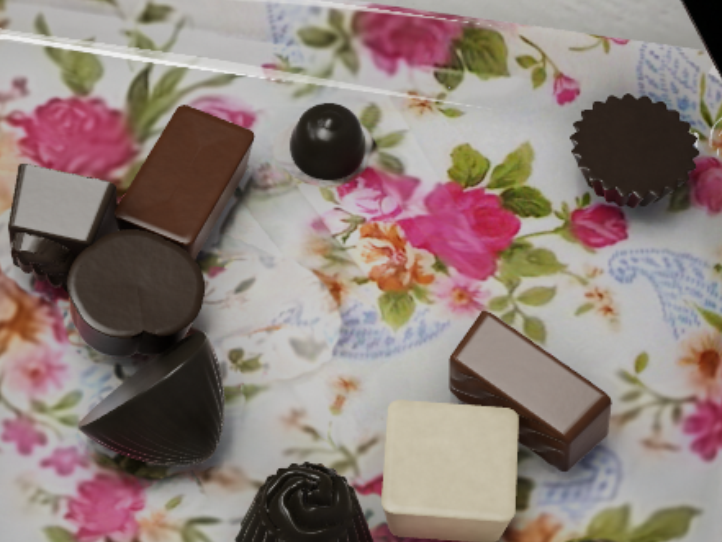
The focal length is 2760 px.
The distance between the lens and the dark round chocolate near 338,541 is 56 cm.
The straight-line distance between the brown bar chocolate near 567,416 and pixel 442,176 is 8 cm.
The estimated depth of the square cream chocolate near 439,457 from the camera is 57 cm.
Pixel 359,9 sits 65 cm from the camera.
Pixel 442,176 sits 63 cm from the camera.
